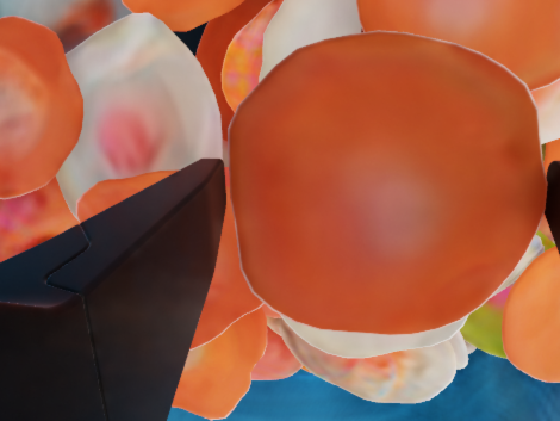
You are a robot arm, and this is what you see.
Q: Looking at this photo, what's the depth of the surface at x=496, y=93, in metres? Roughly is fine. Answer in a sentence.
A: Measured from the camera, the surface at x=496, y=93 is 0.10 meters away.
Q: how far apart the surface at x=496, y=93 and the orange cracker @ x=2, y=81
Use metres. Roughly is fine. Answer in a sentence.
A: The surface at x=496, y=93 and the orange cracker @ x=2, y=81 are 0.17 meters apart.
Q: Say which is more distant from the camera: the orange cracker @ x=2, y=81 or the surface at x=219, y=390. Answer in a sentence.
A: Of the orange cracker @ x=2, y=81 and the surface at x=219, y=390, the one farther from the camera is the surface at x=219, y=390.
Q: Quick sanity check: the surface at x=505, y=143 more than 0.069 meters out from the camera? (Y/N)
A: Y
